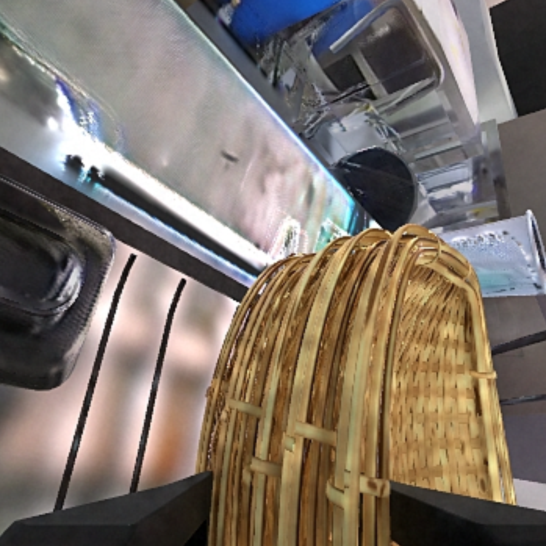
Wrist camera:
Question: Q: fingertip offset to pixel (412, 382) in gripper frame? Roughly is fine.
Answer: 6 cm right, 2 cm up and 6 cm forward in the hand's frame.

Question: For alignment with pixel (60, 298), what lateral step should the arm take? Roughly is fine.
Answer: Something like 7 cm left.

Question: Left or right: which way must the jaws travel to line up with pixel (57, 227)?
Answer: left

